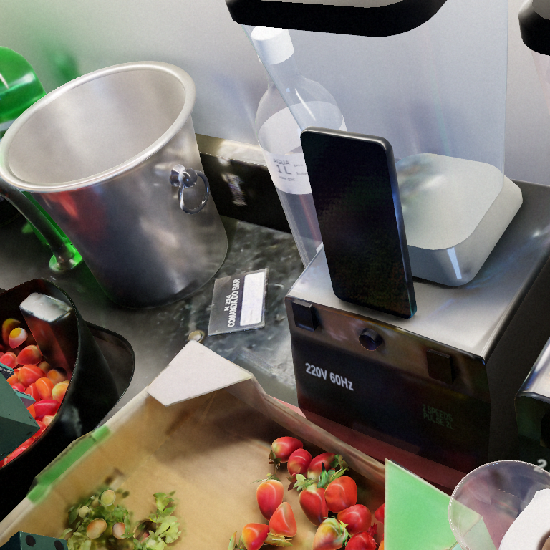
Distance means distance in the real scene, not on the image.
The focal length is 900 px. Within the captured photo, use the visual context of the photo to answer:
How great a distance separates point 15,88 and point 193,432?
45.5cm

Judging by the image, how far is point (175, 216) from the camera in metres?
0.969

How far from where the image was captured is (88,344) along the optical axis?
953mm

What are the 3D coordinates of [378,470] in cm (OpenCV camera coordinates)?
(8.4, 16.0, 73.7)

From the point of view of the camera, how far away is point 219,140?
1.071 m

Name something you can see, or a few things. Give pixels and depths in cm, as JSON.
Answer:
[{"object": "green leafy sprig", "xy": [172, 520], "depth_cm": 80.3}, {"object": "strawberry", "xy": [338, 536], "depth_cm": 72.6}, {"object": "metal ice bucket", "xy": [159, 197], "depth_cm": 93.9}, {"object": "black phone", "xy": [369, 214], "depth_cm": 64.7}, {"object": "dark grey card", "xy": [239, 301], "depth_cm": 100.6}]

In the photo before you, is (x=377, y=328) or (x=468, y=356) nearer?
(x=468, y=356)

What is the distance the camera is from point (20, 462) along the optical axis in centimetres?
86.5

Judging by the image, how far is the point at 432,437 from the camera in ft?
2.395

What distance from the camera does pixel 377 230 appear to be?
652 mm

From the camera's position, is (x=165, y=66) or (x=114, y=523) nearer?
(x=114, y=523)

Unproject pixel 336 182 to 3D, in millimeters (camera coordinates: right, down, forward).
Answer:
(44, -67, 649)

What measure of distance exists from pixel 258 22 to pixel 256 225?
52.9cm

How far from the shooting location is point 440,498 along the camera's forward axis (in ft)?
2.212

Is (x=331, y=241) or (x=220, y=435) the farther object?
(x=220, y=435)

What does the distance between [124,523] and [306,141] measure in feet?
1.265

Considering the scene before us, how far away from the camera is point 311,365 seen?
0.787 m

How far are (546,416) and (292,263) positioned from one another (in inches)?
18.08
